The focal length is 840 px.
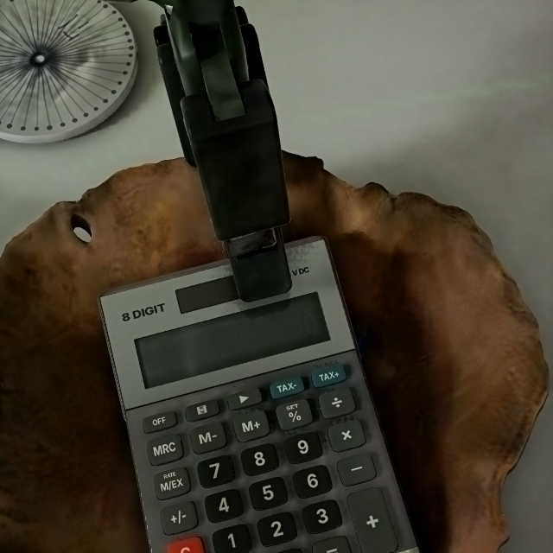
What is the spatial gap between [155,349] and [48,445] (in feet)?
0.191

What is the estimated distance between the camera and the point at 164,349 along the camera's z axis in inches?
14.02

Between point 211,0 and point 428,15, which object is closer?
point 211,0

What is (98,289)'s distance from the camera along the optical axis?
0.372m

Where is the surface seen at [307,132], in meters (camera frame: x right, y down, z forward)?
(0.016, -0.077, 0.450)

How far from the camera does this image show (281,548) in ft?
1.060

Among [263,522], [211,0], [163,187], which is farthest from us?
[163,187]

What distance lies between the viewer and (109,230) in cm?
37.2

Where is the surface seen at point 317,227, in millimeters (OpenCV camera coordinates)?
(19, -22, 383)

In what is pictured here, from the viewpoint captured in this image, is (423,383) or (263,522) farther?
(423,383)

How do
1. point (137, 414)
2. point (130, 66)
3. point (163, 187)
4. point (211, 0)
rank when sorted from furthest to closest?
point (130, 66)
point (163, 187)
point (137, 414)
point (211, 0)

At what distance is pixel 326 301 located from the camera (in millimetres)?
359

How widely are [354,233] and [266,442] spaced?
0.103 m

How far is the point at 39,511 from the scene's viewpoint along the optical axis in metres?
0.338

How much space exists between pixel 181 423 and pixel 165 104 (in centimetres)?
19.1

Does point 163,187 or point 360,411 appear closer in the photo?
point 360,411

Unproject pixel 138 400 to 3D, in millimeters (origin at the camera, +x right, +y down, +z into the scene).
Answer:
(-57, 52, 351)

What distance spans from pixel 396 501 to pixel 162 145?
8.83 inches

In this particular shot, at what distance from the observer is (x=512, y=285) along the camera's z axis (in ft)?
1.181

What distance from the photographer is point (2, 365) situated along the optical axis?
0.348 metres

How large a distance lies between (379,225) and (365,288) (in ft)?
0.104

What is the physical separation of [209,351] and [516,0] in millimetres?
287

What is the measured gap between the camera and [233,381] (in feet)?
1.154
